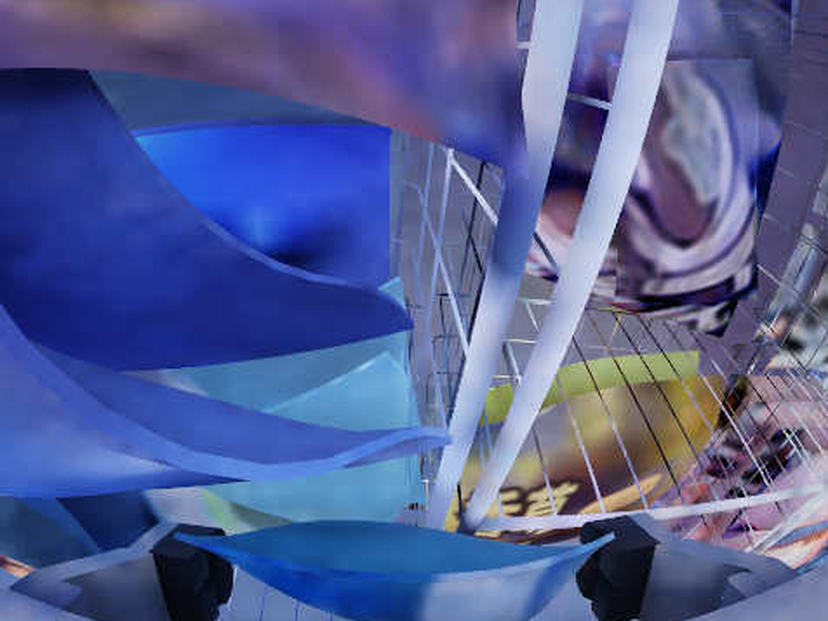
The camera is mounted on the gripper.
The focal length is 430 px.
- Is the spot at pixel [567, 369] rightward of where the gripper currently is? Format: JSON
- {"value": true}
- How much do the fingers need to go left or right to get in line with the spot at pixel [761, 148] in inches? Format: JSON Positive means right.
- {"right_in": 6.7}
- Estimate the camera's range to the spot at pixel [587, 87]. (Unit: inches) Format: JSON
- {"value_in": 5.5}
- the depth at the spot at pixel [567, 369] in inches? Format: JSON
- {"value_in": 8.3}
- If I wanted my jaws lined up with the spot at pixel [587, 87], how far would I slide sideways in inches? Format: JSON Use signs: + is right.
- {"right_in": 2.9}
